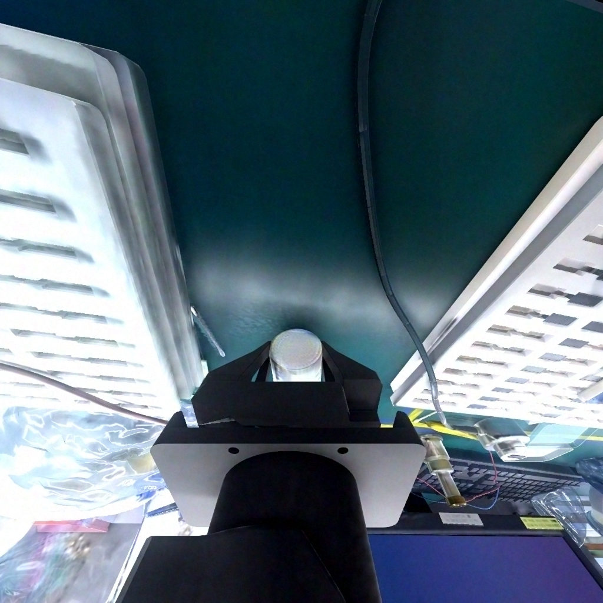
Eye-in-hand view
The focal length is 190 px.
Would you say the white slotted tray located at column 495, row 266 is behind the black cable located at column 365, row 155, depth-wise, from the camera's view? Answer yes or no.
yes
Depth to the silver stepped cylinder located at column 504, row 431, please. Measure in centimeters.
Roughly 27.8 centimeters from the viewpoint.
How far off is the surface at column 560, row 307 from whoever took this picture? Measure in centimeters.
It's roughly 14.5 centimeters from the lens.
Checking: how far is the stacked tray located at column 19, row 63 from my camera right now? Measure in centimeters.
6.5 centimeters or so.
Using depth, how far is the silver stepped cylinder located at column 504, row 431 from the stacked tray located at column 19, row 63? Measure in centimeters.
52.6 centimeters
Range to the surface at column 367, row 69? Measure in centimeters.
Roughly 8.6 centimeters.
